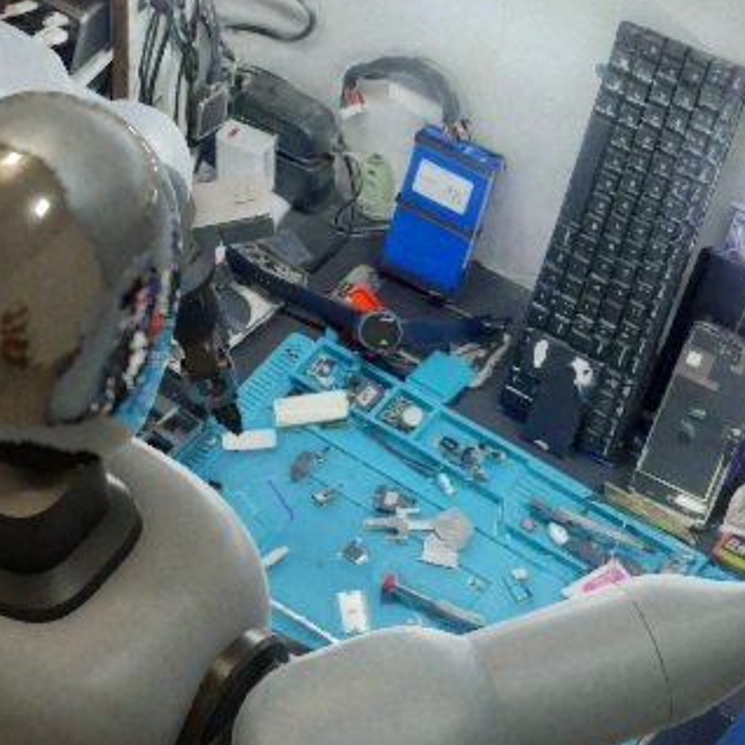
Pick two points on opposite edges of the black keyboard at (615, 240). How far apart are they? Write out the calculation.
Physical span: about 11.3 cm
Opposite edges: (557, 220), (686, 266)
Apparent span = sqrt((686 - 557)^2 + (266 - 220)^2) = 137 px
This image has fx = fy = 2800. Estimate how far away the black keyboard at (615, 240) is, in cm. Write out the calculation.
Depth = focal length * physical span / apparent span = 2800 * 11.3 / 137 = 230.9 cm
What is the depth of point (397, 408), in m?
2.324
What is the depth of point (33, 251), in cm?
133.0
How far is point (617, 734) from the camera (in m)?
1.561
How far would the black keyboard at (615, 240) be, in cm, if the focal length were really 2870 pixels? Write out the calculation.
Depth = focal length * physical span / apparent span = 2870 * 11.3 / 137 = 236.7 cm
